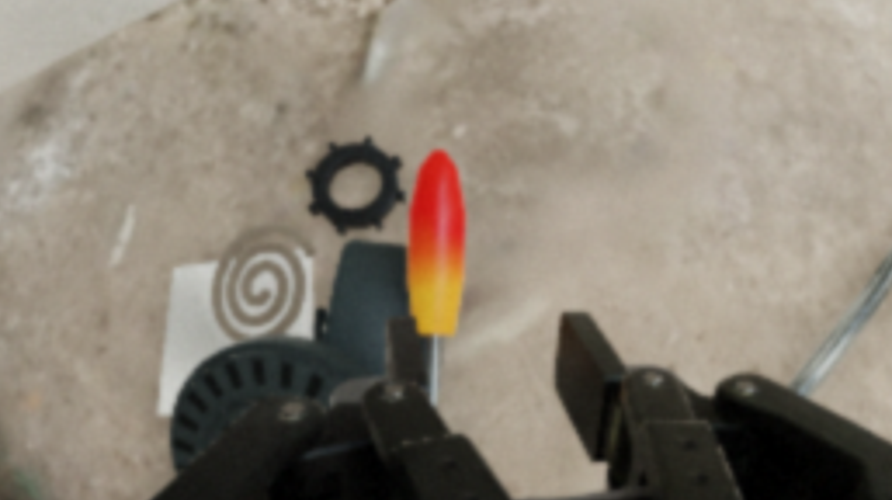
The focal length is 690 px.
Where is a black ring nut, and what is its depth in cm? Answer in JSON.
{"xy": [376, 217], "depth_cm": 34.6}
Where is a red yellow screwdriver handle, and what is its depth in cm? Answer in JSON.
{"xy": [446, 237], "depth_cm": 27.6}
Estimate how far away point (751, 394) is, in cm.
11.7
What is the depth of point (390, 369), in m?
0.14
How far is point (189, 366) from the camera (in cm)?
32.7
